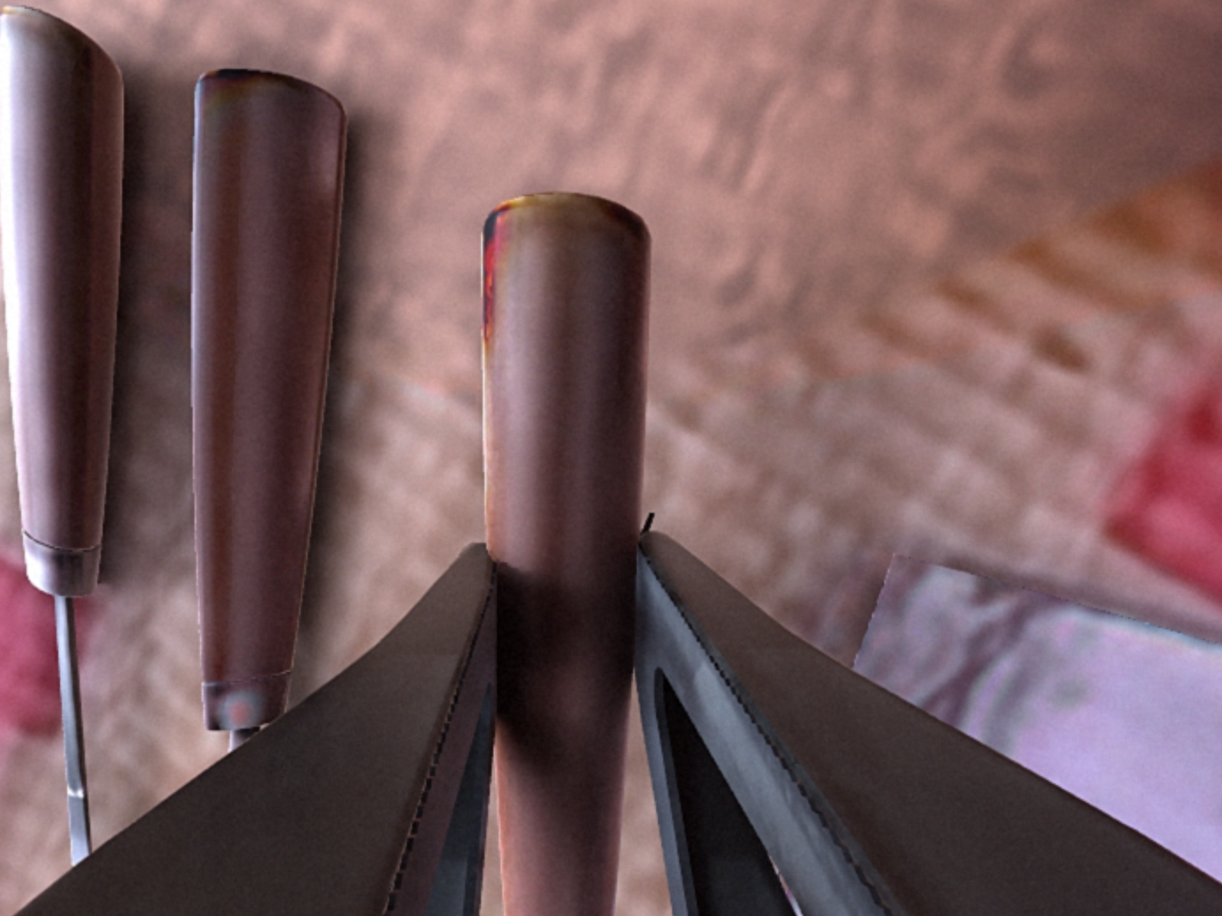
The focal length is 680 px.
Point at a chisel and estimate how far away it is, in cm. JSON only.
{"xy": [600, 290], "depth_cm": 7.8}
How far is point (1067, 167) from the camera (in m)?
0.10
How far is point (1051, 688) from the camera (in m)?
0.10
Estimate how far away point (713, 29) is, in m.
0.11
